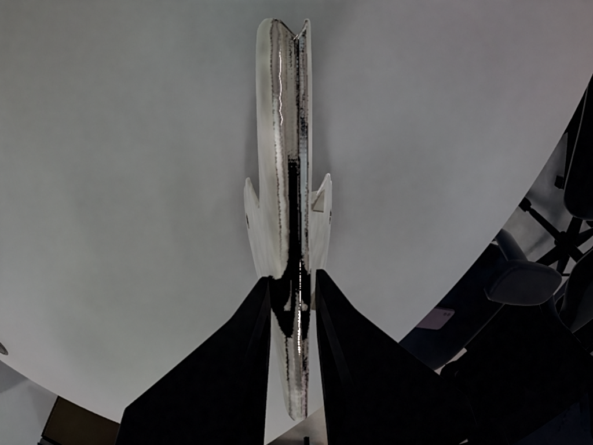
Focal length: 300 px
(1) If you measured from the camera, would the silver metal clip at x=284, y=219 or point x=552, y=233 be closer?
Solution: The silver metal clip at x=284, y=219
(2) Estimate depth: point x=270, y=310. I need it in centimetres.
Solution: 11.1 cm
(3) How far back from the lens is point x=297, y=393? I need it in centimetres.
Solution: 12.1 cm
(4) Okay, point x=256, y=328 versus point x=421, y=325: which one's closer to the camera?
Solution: Point x=256, y=328
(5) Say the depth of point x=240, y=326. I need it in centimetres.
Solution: 7.4 cm
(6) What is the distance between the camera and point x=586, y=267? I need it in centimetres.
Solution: 62.8 cm
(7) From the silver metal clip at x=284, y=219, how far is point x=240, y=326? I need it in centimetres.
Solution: 3.0 cm
